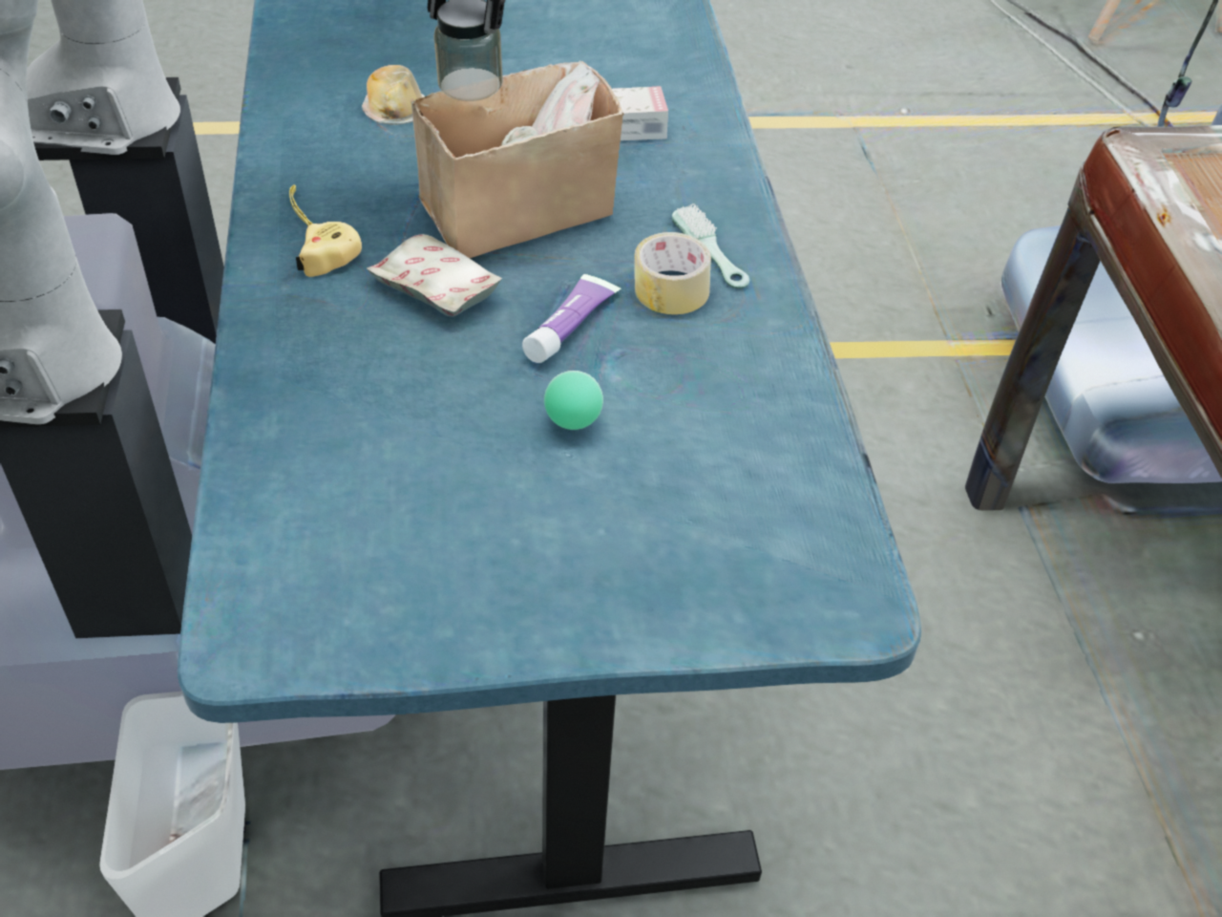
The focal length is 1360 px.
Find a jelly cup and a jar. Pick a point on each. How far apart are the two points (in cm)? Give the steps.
Jelly cup: at (395, 104), depth ≈ 189.3 cm
Jar: at (456, 78), depth ≈ 160.9 cm
Offset in the image plane ≈ 12.5 cm
Depth offset = 189.3 - 160.9 = 28.4 cm
Total distance = √(offset in the image plane² + depth offset²) = √(12.5² + 28.4²) = 31.0 cm
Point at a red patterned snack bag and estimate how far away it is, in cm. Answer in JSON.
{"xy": [421, 266], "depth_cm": 164.8}
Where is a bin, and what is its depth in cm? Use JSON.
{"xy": [195, 815], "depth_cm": 185.6}
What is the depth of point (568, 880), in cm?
190.1
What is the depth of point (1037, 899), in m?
1.967
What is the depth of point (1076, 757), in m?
2.129
